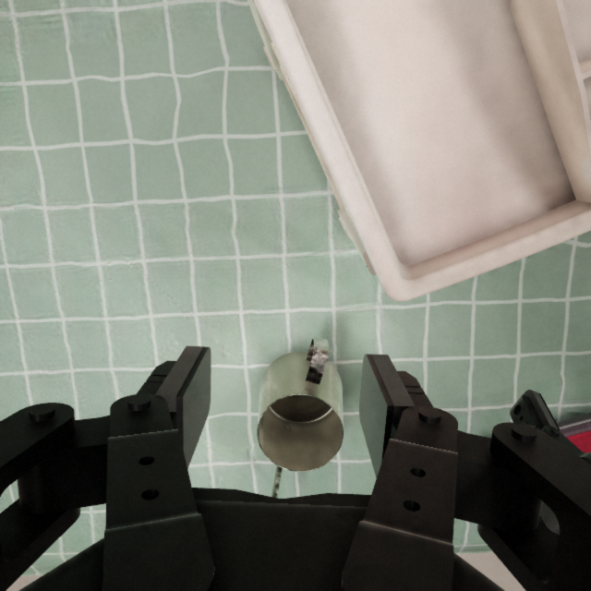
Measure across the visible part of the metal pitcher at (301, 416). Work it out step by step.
Real size ≈ 6.1 cm
Edge pixels: (257, 418), (342, 415)
Size in pixels = sqrt((342 - 257)^2 + (418 - 415)^2) = 85 px
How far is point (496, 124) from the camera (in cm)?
21.2
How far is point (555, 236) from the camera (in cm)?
20.2
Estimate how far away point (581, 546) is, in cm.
8.4
